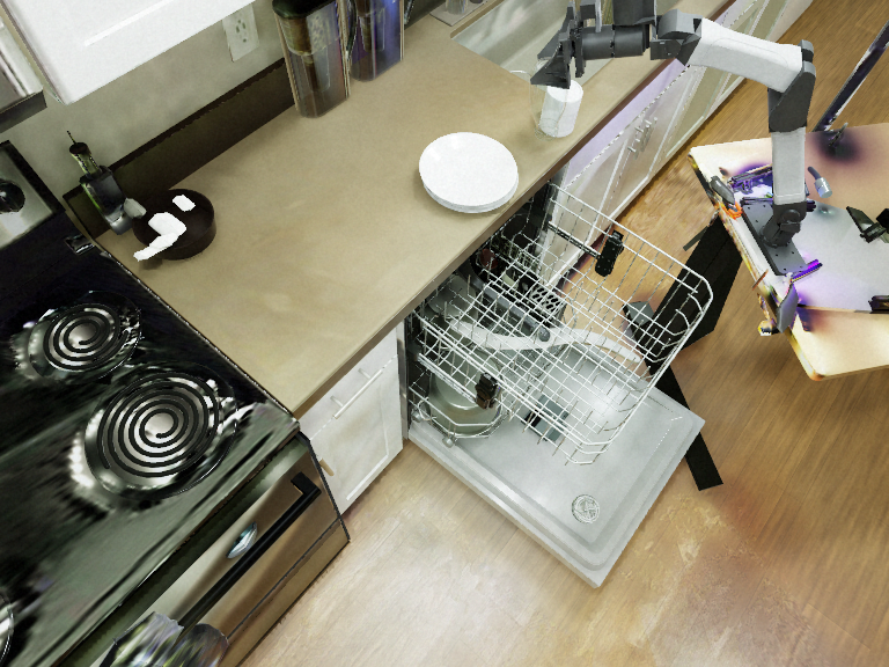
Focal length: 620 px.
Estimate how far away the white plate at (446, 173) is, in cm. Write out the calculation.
Physical size ≈ 20.5 cm
Opposite edges: (419, 169), (517, 169)
Size in the image = 517 - 419 = 98 px
Depth = focal length · physical size / size in the image = 620 · 20.5 / 98 = 129.7 cm
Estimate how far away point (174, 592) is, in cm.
100.6
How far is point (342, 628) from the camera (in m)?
1.713
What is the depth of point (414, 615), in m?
1.737
